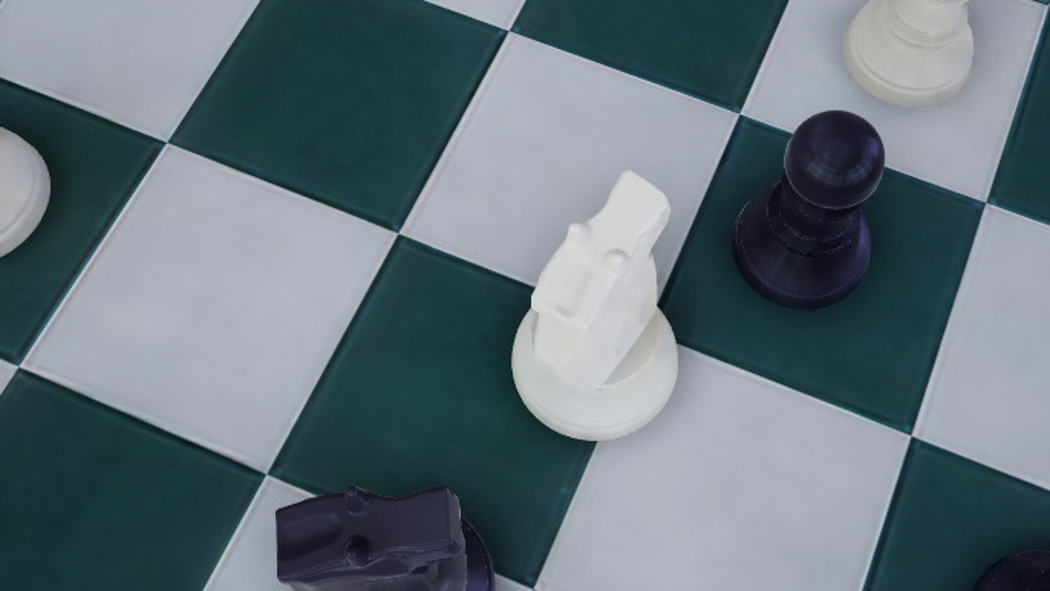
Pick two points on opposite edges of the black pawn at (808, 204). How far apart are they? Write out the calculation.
True size ≈ 1.6 cm
Endpoints: (775, 182), (869, 245)
Size in pixels = sqrt((869 - 775)^2 + (245 - 182)^2) = 113 px
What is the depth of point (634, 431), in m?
0.163
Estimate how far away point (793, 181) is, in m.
0.151
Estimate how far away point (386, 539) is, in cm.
12.0
